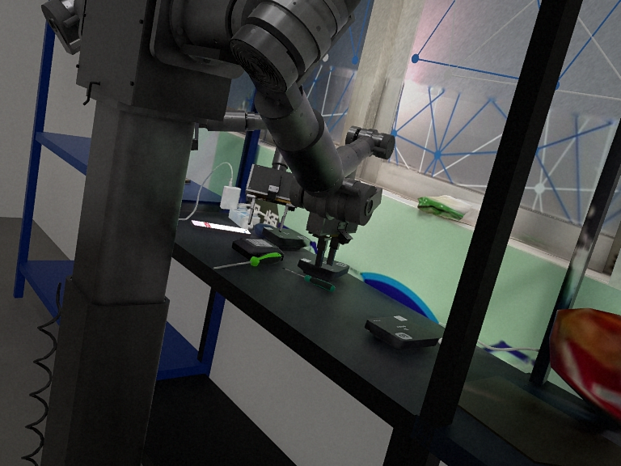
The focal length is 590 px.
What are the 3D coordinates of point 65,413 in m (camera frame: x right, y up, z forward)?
(-0.469, -0.347, 1.128)

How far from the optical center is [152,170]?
3.423 feet

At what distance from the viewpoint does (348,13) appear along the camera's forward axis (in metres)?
0.76

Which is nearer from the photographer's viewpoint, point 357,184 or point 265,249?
point 357,184

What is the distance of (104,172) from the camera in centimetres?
103.3

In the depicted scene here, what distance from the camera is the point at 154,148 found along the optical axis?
1.03 meters

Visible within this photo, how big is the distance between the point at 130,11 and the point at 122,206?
0.32 metres

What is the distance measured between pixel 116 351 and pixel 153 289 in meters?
0.13

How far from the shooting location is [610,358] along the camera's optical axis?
102.4 centimetres

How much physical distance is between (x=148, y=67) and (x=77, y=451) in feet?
2.39

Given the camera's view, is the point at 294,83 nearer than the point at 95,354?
Yes

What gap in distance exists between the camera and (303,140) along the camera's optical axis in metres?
0.84

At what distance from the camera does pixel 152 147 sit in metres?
1.03

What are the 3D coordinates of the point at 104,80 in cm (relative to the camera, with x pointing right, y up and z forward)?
(-35.2, 26.0, 100.4)

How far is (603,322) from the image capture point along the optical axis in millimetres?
1051

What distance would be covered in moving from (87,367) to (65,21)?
0.73 metres

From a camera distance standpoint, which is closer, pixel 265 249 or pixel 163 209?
pixel 163 209

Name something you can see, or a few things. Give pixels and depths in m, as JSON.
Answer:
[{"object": "screwdriver", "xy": [267, 260], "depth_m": 1.498}, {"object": "smartphone", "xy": [236, 230], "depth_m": 1.746}]
